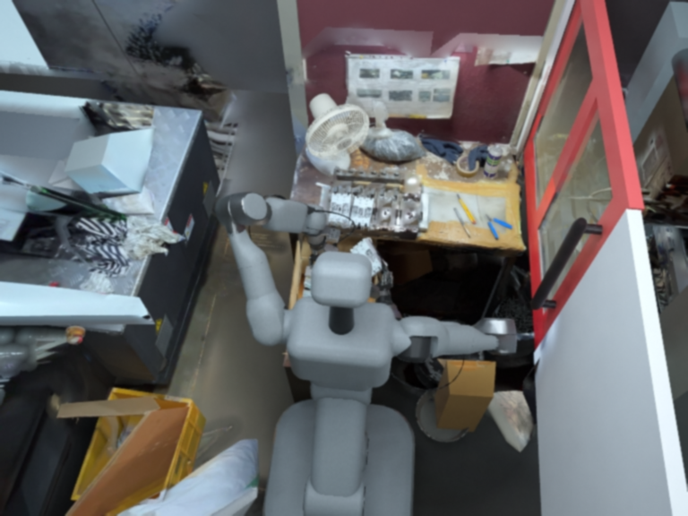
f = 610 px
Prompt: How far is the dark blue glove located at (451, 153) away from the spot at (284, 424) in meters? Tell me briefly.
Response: The distance is about 1.33 metres.

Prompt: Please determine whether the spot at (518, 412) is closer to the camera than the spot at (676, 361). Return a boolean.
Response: False

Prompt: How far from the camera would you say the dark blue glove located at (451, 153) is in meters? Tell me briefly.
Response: Close to 2.60 metres.

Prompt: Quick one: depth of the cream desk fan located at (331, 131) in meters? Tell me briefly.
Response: Maybe 2.36 metres.

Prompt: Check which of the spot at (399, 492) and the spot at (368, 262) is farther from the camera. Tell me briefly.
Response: Farther: the spot at (399, 492)

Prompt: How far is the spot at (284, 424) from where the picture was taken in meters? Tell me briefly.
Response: Roughly 2.48 metres.

